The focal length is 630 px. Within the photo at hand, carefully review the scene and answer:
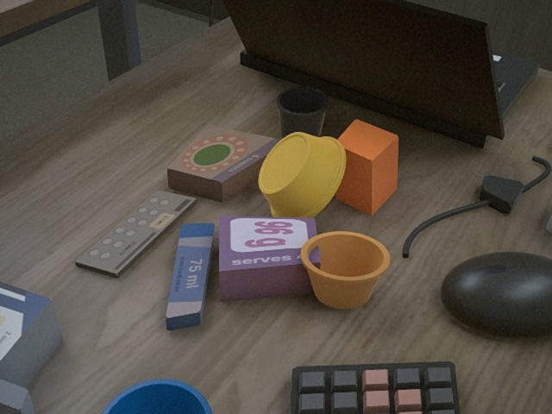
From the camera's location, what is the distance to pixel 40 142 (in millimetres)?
689

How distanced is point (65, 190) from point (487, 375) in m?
0.42

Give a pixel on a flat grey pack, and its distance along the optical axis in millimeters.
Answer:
[134,235], 567 millimeters

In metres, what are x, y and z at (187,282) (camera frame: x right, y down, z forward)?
(-0.071, 0.061, 0.512)

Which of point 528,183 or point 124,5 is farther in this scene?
point 124,5

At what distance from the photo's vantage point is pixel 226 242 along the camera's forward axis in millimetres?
519

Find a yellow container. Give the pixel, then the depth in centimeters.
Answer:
(319, 170), 54.9 centimeters

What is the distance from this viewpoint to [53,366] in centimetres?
46.4

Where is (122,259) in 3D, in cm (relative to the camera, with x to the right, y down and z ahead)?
(-13.1, 4.5, 54.4)

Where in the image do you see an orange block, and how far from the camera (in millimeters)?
[369, 185], 591 millimeters

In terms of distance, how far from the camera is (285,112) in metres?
0.68

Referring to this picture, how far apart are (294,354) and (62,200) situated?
283 millimetres

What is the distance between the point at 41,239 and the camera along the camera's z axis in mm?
570

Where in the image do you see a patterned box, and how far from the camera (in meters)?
(231, 162), 0.626 meters

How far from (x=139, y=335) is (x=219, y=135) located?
25.1 cm

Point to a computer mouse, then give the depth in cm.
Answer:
(489, 303), 48.4 cm

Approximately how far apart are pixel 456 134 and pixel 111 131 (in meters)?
0.39

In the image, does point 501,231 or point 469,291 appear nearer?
point 469,291

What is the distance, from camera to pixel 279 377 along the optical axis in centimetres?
46.2

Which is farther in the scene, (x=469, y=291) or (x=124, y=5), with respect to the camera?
(x=124, y=5)

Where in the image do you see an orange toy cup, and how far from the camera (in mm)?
(351, 251), 529 mm

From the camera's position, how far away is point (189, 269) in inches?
20.61

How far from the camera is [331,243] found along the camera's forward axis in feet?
1.72
